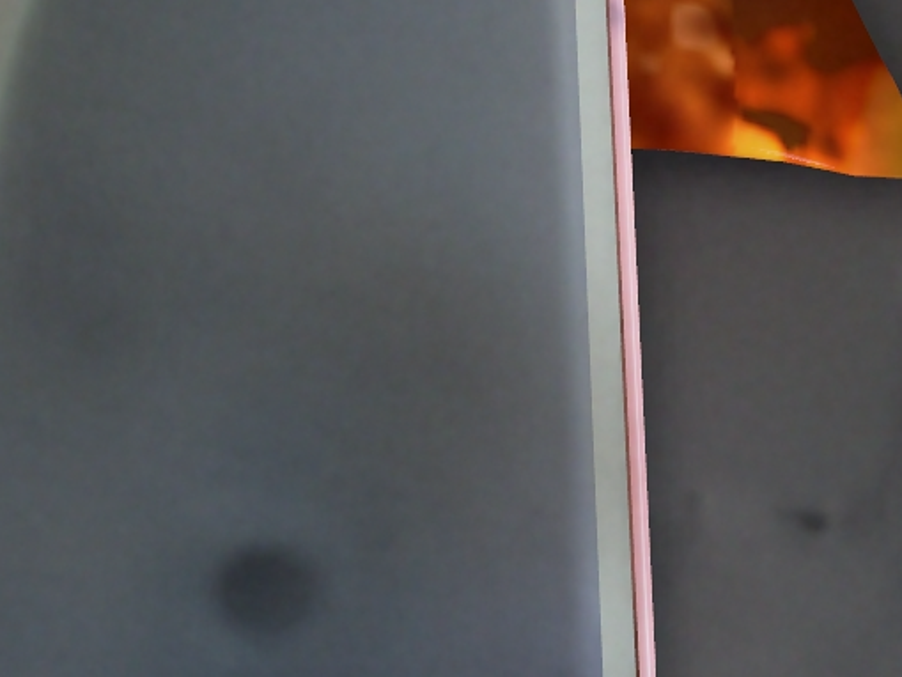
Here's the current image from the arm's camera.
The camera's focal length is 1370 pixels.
**The gripper should point straight at the orange snack packet at (720, 20). How far must it move in each in-plane direction? Measure in m.**
0.044 to the right and 0.039 up

**Operator check: the point at (505, 61) left or right of TCP?**
right

**Still short of the orange snack packet at (720, 20) after the jaws advance 0.06 metres straight ahead?**
no

